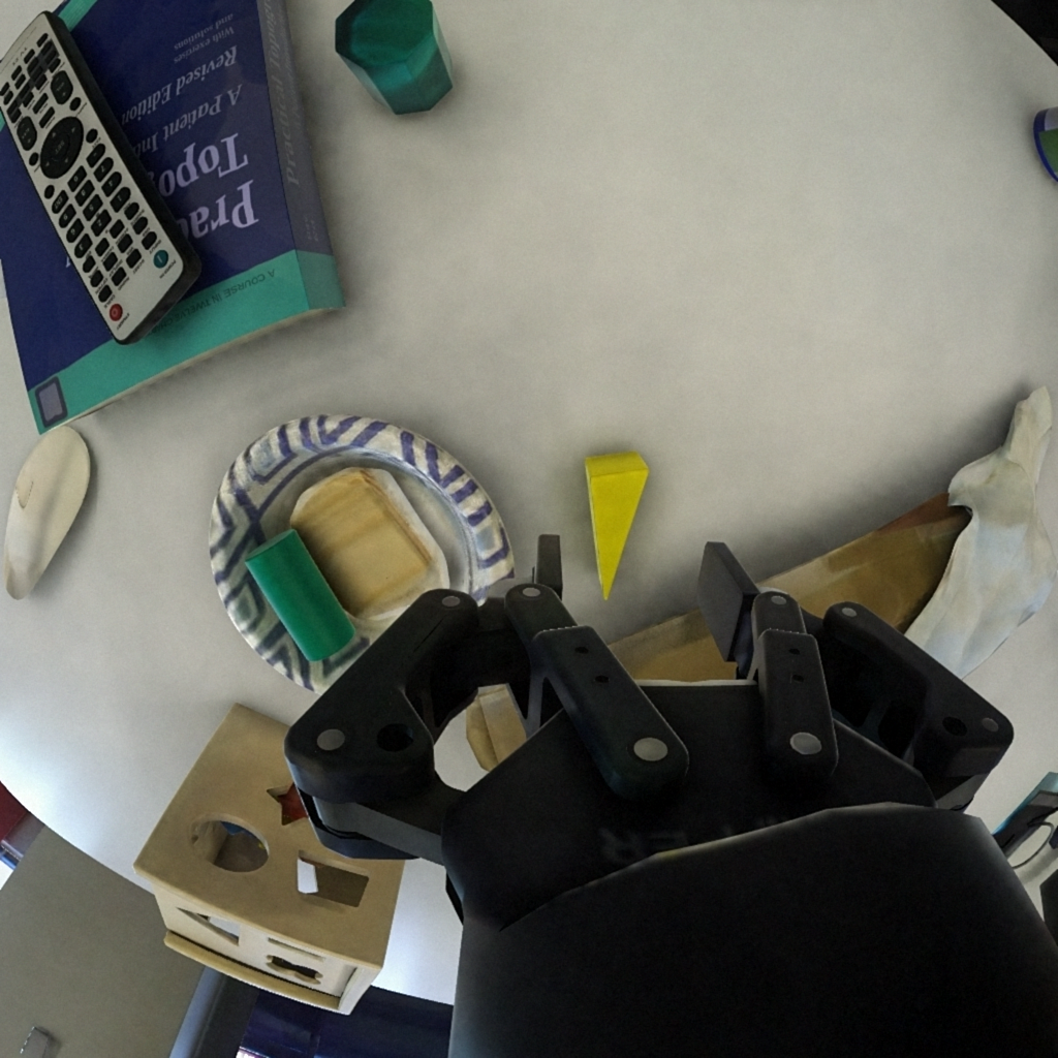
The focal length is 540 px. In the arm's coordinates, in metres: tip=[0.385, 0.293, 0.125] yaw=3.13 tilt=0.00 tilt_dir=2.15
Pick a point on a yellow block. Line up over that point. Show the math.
Yellow block: at (618, 511)
Going straight down, the gripper lands at: (609, 502)
Error right in the image ≈ 0.004 m
Error up in the image ≈ -0.004 m
Image right, in the arm's axes = (cos(yaw), sin(yaw)) = (cos(3.13), sin(3.13)) = (-1.000, 0.012)
Image up, in the arm's axes = (-sin(yaw), cos(yaw)) = (-0.012, -1.000)
Move = error right × image right + error up × image up = 0.004 × (-1.000, 0.012) + (-0.004) × (-0.012, -1.000) = (-0.004, 0.004) m
Goal = tip + move = (0.385, 0.293) + (-0.004, 0.004) = (0.381, 0.297) m
Length of the move = √((-0.004)² + 0.004²) = 0.006 m
Already lined up (within 0.02 m)? 0.006 < 0.02, so yes
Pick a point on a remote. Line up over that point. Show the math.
Remote: at (87, 149)
Going straight down, the gripper lands at: (609, 502)
Error right in the image ≈ -0.225 m
Error up in the image ≈ 0.161 m
Image right, in the arm's axes = (cos(yaw), sin(yaw)) = (cos(3.13), sin(3.13)) = (-1.000, 0.012)
Image up, in the arm's axes = (-sin(yaw), cos(yaw)) = (-0.012, -1.000)
Move = error right × image right + error up × image up = -0.225 × (-1.000, 0.012) + 0.161 × (-0.012, -1.000) = (0.223, -0.164) m
Goal = tip + move = (0.385, 0.293) + (0.223, -0.164) = (0.608, 0.129) m
Length of the move = √(0.223² + (-0.164)²) = 0.277 m
Already lined up (within 0.02 m)? 0.277 ≥ 0.02, so no
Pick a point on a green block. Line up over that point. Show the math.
Green block: at (279, 561)
Going straight down, the gripper lands at: (609, 502)
Error right in the image ≈ -0.146 m
Error up in the image ≈ -0.034 m
Image right, in the arm's axes = (cos(yaw), sin(yaw)) = (cos(3.13), sin(3.13)) = (-1.000, 0.012)
Image up, in the arm's axes = (-sin(yaw), cos(yaw)) = (-0.012, -1.000)
Move = error right × image right + error up × image up = -0.146 × (-1.000, 0.012) + (-0.034) × (-0.012, -1.000) = (0.146, 0.032) m
Goal = tip + move = (0.385, 0.293) + (0.146, 0.032) = (0.531, 0.325) m
Length of the move = √(0.146² + 0.032²) = 0.149 m
Already lined up (within 0.02 m)? 0.149 ≥ 0.02, so no
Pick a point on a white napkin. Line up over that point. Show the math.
White napkin: at (1010, 533)
Going straight down, the gripper lands at: (609, 502)
Error right in the image ≈ 0.207 m
Error up in the image ≈ 0.009 m (as if seen from straight overhead; perspective puts the point's pixel below the landing spot)
Image right, in the arm's axes = (cos(yaw), sin(yaw)) = (cos(3.13), sin(3.13)) = (-1.000, 0.012)
Image up, in the arm's axes = (-sin(yaw), cos(yaw)) = (-0.012, -1.000)
Move = error right × image right + error up × image up = 0.207 × (-1.000, 0.012) + 0.009 × (-0.012, -1.000) = (-0.207, -0.007) m
Goal = tip + move = (0.385, 0.293) + (-0.207, -0.007) = (0.178, 0.286) m
Length of the move = √((-0.207)² + (-0.007)²) = 0.207 m
Already lined up (within 0.02 m)? 0.207 ≥ 0.02, so no
